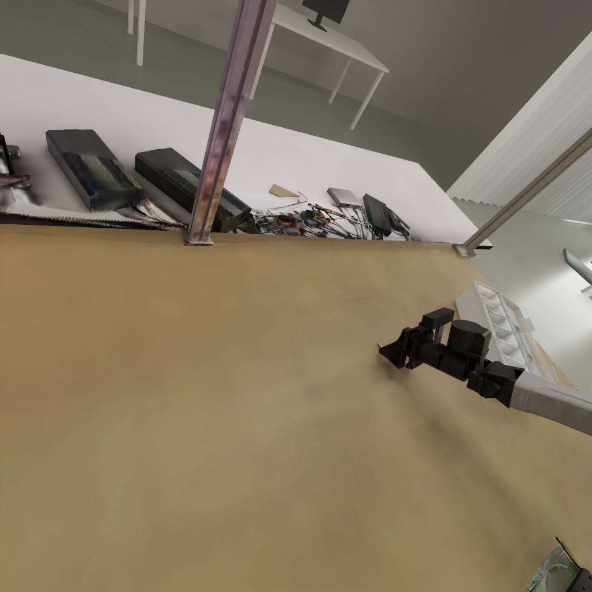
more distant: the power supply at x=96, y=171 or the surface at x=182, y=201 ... surface at x=182, y=201
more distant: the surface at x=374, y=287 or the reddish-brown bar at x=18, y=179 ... surface at x=374, y=287
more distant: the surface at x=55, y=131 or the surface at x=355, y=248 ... surface at x=355, y=248
